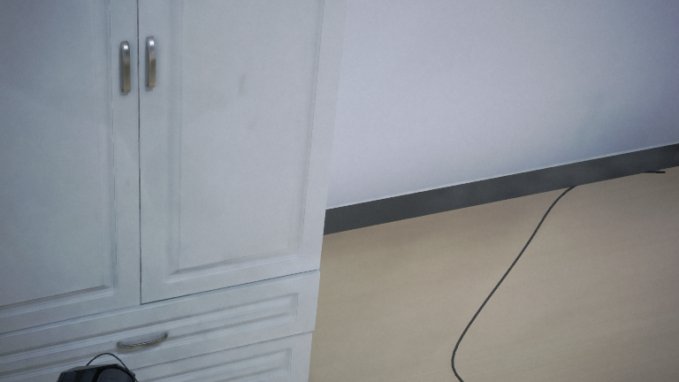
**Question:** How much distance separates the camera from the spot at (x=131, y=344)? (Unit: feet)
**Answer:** 9.5 ft or so.

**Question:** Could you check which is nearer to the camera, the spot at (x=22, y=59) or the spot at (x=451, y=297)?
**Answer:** The spot at (x=22, y=59) is in front.

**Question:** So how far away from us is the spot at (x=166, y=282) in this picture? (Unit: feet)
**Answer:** The spot at (x=166, y=282) sits about 9.3 ft away.

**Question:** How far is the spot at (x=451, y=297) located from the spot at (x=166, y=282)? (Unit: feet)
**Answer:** I'd say 3.3 ft.

